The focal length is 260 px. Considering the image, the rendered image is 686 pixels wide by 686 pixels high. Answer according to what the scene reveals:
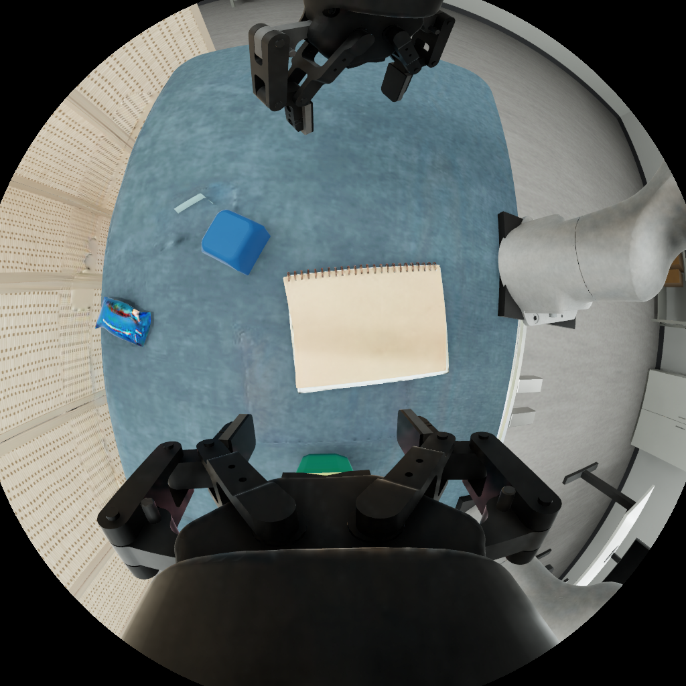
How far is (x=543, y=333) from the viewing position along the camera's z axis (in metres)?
1.156

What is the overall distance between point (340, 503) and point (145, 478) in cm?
6.8

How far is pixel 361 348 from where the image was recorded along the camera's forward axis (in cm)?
32.6

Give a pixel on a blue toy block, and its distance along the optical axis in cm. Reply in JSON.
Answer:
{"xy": [228, 244], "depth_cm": 25.1}

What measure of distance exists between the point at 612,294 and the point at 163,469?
38.4 cm

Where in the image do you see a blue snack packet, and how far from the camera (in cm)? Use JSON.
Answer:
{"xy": [128, 319], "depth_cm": 28.0}

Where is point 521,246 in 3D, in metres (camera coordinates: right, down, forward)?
(0.252, -0.136, 0.280)

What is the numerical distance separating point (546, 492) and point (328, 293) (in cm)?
29.7

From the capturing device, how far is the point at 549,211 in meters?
1.080

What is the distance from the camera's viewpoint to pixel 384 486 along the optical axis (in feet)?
0.197

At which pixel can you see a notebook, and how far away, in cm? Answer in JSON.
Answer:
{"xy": [362, 318], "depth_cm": 32.2}

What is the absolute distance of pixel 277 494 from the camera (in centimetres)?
5.6

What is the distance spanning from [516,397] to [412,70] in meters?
1.510

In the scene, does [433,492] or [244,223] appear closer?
[433,492]

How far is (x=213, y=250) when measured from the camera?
251mm

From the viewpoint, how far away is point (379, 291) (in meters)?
0.320

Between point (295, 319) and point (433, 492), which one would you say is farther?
point (295, 319)

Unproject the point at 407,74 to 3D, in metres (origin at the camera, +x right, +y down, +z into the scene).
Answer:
(0.052, -0.215, 0.117)

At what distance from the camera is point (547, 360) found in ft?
3.866
